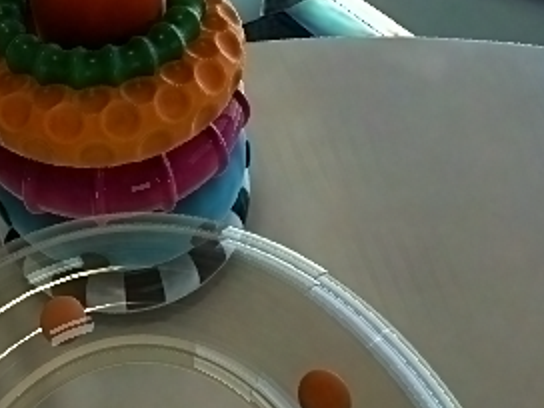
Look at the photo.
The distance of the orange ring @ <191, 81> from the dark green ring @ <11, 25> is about 50 mm.
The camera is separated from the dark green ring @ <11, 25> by 114 mm.
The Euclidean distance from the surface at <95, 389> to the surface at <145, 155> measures 96 mm.
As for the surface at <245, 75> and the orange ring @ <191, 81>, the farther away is the surface at <245, 75>.
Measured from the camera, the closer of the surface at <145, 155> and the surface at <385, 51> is the surface at <145, 155>.
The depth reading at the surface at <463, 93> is 288 mm.
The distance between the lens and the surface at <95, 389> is 179 mm.
